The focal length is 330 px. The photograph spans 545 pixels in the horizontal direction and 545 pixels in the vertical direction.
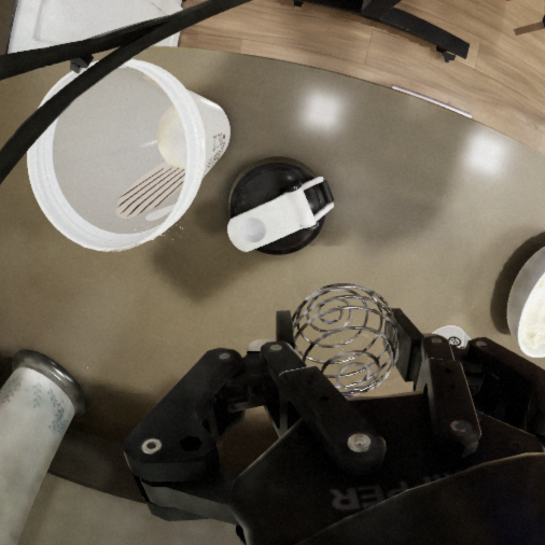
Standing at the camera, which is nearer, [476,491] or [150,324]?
[476,491]

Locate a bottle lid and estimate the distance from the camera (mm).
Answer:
[267,218], 282 mm

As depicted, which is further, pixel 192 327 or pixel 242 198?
pixel 192 327

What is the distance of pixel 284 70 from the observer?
267 millimetres

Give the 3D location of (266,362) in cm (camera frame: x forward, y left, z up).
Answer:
(11.1, 0.2, -3.1)

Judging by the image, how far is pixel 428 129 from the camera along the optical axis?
28.5cm

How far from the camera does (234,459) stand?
53.1cm

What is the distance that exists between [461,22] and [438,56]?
0.204 meters

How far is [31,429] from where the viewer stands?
345mm

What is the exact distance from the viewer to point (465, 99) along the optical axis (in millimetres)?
1040

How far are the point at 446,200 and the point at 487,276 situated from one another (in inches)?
4.91

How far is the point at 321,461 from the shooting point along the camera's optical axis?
0.068 m

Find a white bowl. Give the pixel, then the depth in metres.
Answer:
[516,295], 0.315 metres

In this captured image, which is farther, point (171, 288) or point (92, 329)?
point (92, 329)

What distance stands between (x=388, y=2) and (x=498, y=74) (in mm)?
685

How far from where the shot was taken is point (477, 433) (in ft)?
0.201

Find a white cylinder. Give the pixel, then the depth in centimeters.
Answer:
(23, 439), 32.3 centimeters

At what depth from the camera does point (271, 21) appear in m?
0.952

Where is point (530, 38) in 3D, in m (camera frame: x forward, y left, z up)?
(0.866, -1.097, 1.030)
